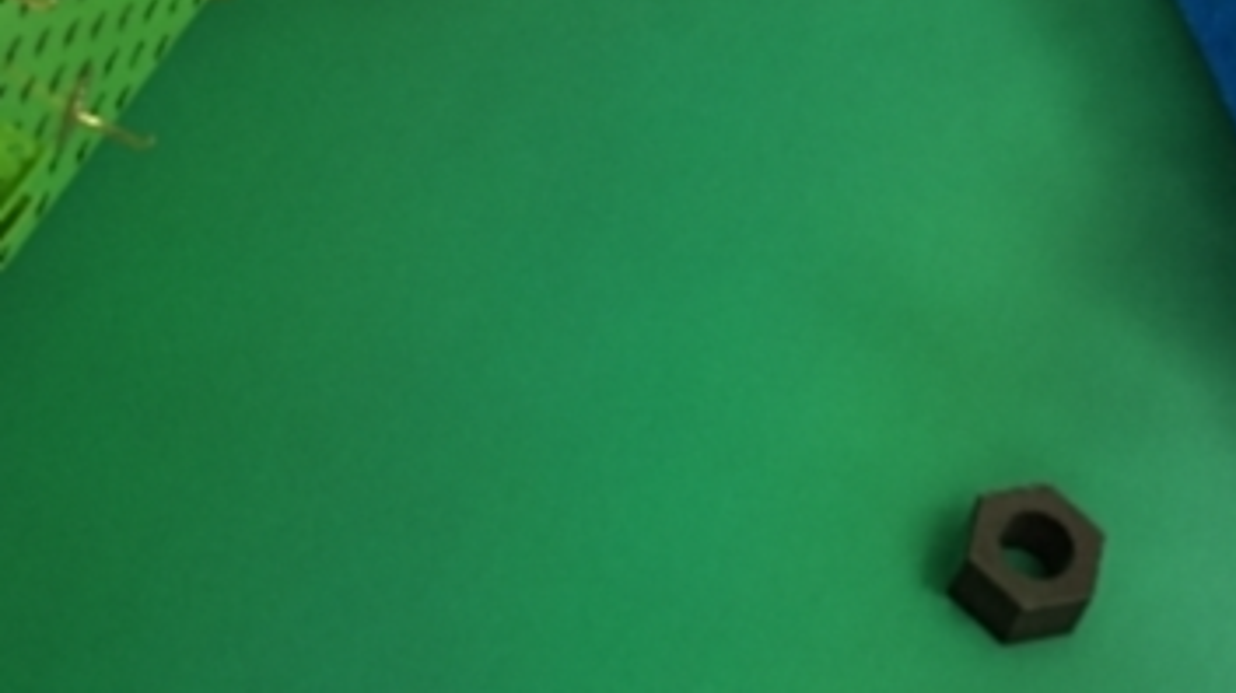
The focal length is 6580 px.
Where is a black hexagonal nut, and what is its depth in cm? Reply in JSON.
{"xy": [1027, 607], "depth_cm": 414.6}
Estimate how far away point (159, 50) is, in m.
4.261
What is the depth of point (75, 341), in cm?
411.3
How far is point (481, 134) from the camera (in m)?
4.297
